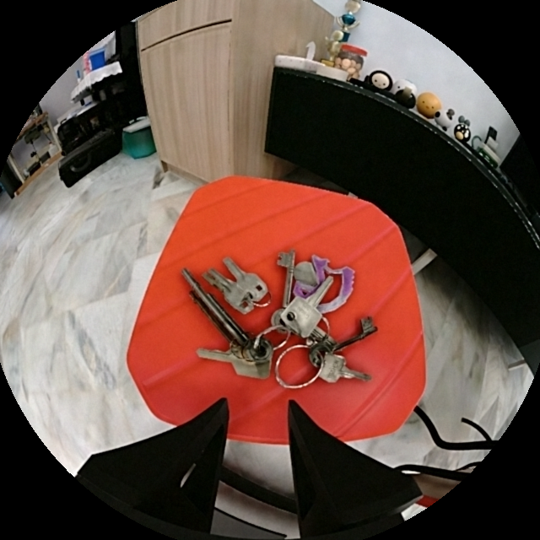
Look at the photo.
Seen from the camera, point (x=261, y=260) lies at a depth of 6.9 inches.
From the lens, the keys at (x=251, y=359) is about 4.8 inches away.
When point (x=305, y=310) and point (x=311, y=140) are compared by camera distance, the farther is point (x=311, y=140).
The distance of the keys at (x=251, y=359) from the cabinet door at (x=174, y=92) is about 34.1 inches.
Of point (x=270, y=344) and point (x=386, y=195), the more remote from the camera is point (x=386, y=195).
